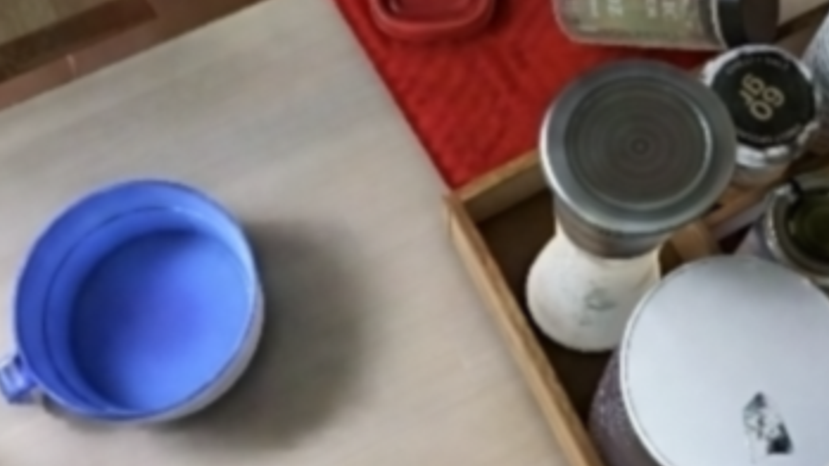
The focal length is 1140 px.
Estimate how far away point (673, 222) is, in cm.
36.5
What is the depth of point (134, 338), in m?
0.546
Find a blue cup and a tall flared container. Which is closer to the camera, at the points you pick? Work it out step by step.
Blue cup: at (179, 336), depth ≈ 54.7 cm
Tall flared container: at (649, 120), depth ≈ 37.9 cm
Compare the depths: 37.9 < 54.7
Answer: tall flared container
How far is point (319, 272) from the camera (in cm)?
56.3
